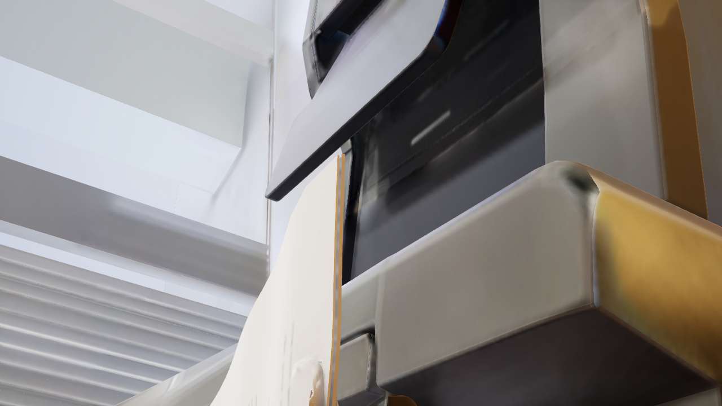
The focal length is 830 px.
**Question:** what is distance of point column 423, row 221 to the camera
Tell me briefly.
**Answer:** The depth is 60.7 cm.

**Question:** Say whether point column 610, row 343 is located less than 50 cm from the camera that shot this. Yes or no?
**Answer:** Yes.

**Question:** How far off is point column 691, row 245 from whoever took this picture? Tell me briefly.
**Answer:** Looks like 22.1 cm.

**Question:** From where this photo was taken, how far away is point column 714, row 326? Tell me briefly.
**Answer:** The camera is 21.3 cm from point column 714, row 326.

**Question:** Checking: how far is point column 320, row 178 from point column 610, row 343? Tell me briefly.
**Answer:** Somewhere around 11.5 cm.

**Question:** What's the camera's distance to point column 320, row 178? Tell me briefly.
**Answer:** Depth: 11.8 cm.

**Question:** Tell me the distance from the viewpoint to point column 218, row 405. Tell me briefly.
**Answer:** About 23.3 cm.

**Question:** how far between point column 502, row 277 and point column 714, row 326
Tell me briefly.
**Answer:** The distance is about 5.5 cm.

